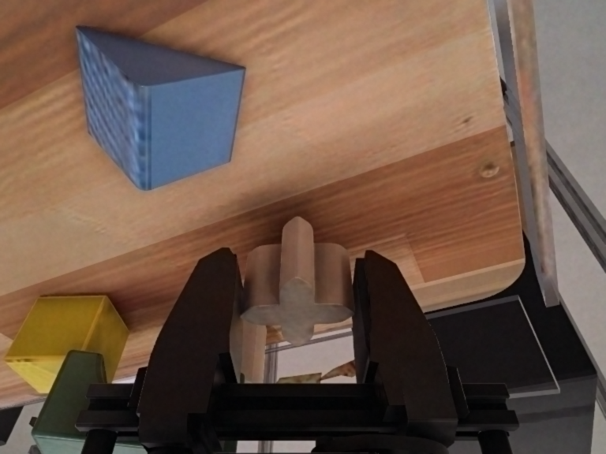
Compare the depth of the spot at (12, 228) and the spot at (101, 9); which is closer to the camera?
the spot at (101, 9)
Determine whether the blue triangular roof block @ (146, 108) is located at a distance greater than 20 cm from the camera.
no
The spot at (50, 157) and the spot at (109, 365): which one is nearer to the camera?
the spot at (50, 157)
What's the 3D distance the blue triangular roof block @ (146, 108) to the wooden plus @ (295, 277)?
roughly 5.4 cm
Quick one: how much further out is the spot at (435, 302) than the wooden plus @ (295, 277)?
roughly 6.4 cm
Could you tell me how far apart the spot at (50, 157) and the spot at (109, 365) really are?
roughly 9.0 cm
